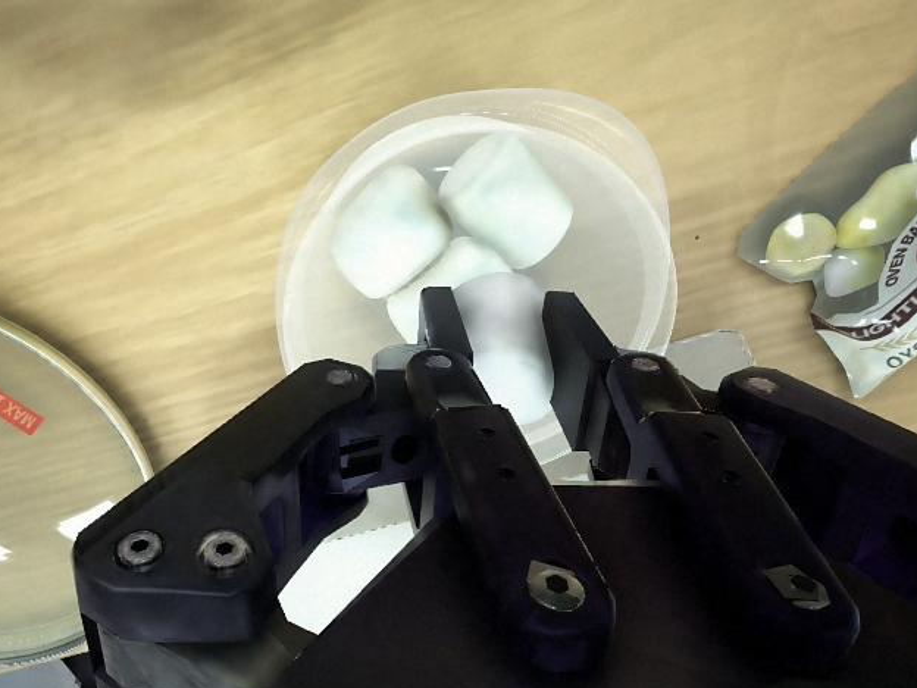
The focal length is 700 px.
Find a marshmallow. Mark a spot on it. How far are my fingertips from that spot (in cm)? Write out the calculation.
Where the fingertips would meet: pixel (493, 326), depth ≈ 17.0 cm
Marshmallow: pixel (415, 218), depth ≈ 18.4 cm
Forward = object depth − fingertip depth = 18.4 − 17.0 = 1.4 cm
Right of the fingertips ≈ -1.8 cm
Down from the fingertips ≈ -2.9 cm
Straight-line distance = √(forward² + right² + down²) = √(1.4² + (-1.8)² + (-2.9)²) = 3.7 cm
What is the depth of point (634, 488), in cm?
9.8
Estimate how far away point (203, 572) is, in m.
0.08
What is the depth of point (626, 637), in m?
0.07
